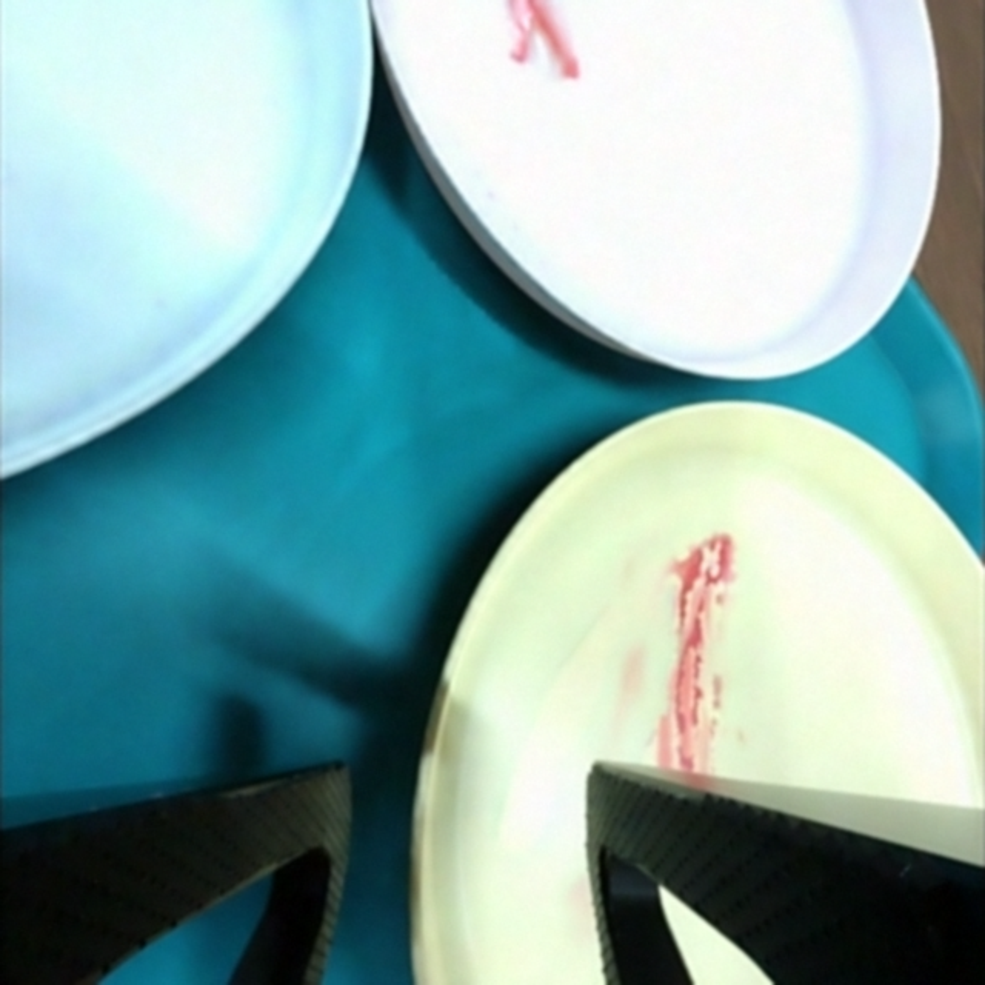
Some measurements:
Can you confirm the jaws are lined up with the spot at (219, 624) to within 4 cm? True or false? false
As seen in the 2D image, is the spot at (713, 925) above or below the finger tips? below
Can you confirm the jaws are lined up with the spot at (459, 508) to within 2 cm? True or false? false
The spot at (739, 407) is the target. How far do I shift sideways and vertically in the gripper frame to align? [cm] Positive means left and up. -6.4, 7.0
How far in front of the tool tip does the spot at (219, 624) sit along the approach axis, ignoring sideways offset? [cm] 1.6
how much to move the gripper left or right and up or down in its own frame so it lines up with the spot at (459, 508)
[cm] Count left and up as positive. 0.4, 4.5
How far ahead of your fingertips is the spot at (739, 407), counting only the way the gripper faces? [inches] 2.1
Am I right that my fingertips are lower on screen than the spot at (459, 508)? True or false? true
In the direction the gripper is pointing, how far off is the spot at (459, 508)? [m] 0.041
